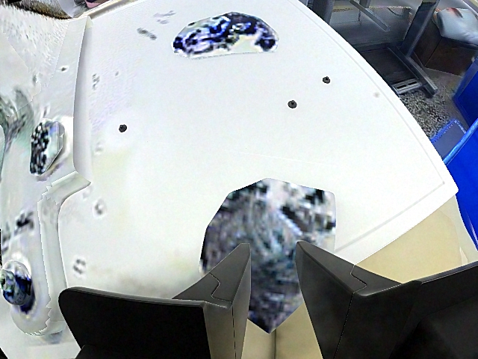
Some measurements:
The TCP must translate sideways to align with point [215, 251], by 3 centimeters to the left.
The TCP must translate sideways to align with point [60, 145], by 13 centimeters to the left.
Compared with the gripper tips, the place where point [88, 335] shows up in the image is lower.
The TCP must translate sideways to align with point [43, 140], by 14 centimeters to the left.
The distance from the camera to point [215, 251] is 13 centimeters.
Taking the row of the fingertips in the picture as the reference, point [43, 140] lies above it.
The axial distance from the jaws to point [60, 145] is 3 centimeters.
